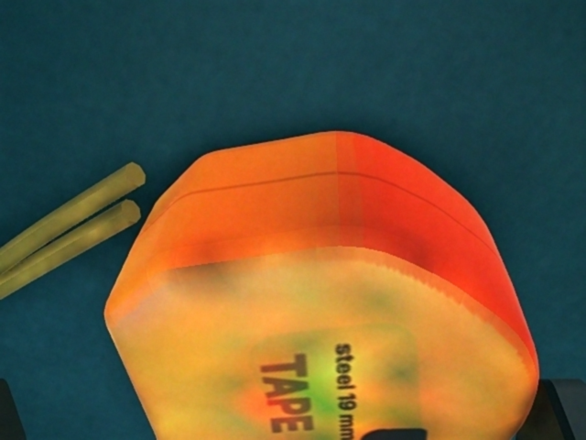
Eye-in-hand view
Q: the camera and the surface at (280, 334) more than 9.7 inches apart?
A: No.
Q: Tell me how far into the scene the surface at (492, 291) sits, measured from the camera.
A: 4.0 inches.
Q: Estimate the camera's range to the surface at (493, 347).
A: 3.9 inches.
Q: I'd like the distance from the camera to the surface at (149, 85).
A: 4.7 inches.
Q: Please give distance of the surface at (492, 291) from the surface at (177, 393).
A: 2.0 inches.
